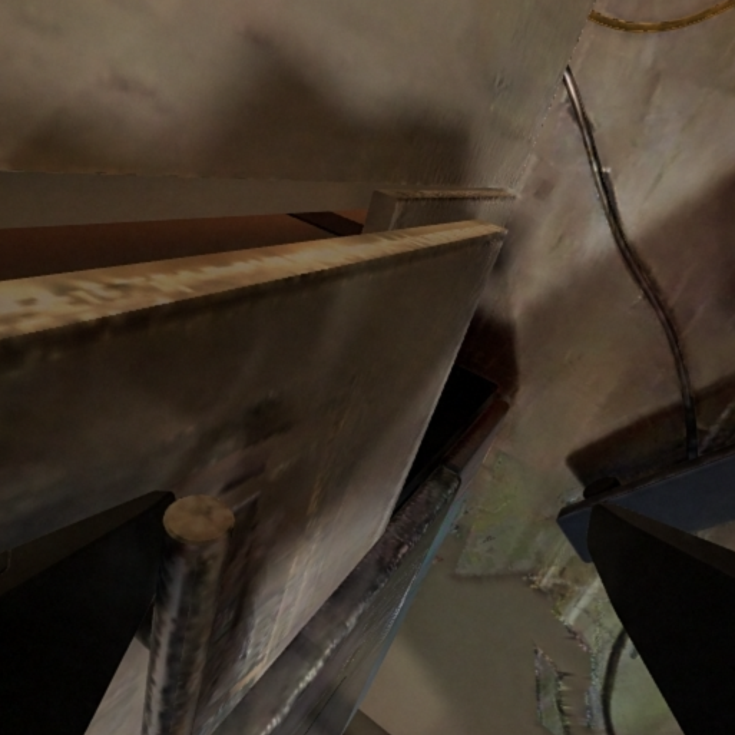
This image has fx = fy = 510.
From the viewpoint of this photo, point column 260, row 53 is eighteen centimetres away.
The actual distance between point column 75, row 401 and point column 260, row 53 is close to fifteen centimetres.
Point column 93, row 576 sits eight centimetres from the camera.
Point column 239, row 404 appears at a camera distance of thirteen centimetres.
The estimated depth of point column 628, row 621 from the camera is nine centimetres.
